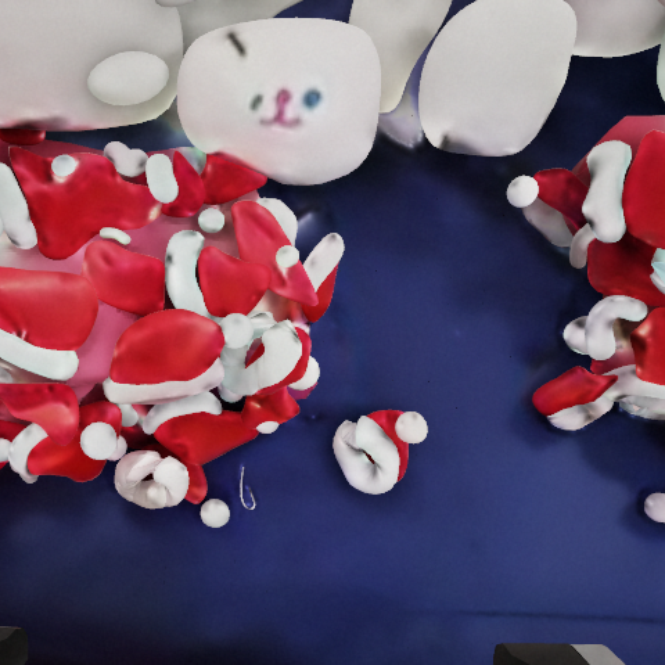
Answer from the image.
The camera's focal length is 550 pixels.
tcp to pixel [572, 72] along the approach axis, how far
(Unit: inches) Pixel [572, 72] is 9.4 inches ahead.
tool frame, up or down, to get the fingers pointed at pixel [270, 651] To aim directly at pixel [270, 651], the end effector must shift, in its own frame, down.
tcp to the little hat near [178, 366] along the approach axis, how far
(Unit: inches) The little hat near [178, 366] is 6.4 inches ahead.
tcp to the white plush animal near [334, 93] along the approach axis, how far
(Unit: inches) The white plush animal near [334, 93] is 7.1 inches ahead.
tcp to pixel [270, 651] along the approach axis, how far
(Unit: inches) Pixel [270, 651] is 9.1 inches ahead.
